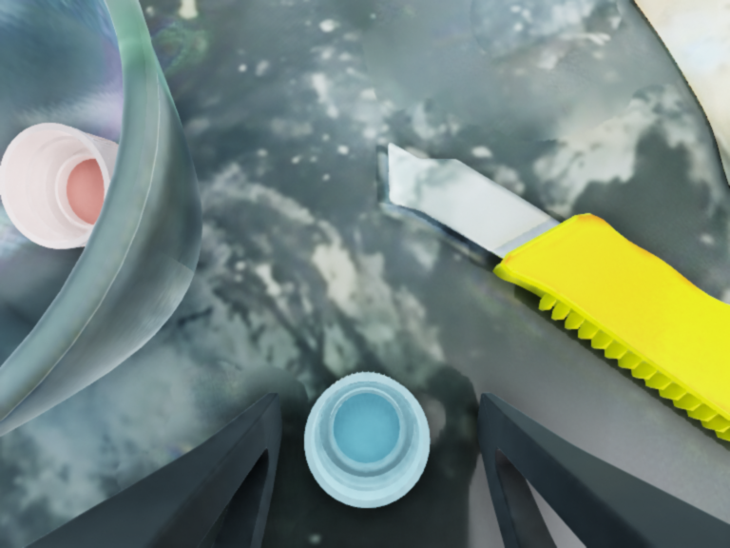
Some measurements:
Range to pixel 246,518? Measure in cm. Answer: 8.5
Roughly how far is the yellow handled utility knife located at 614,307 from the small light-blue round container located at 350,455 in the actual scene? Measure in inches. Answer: 3.3
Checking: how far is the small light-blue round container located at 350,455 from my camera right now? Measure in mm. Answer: 105
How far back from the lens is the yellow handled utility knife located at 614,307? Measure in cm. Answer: 10.4
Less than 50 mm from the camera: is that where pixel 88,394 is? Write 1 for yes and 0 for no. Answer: 0
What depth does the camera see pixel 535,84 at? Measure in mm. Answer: 130
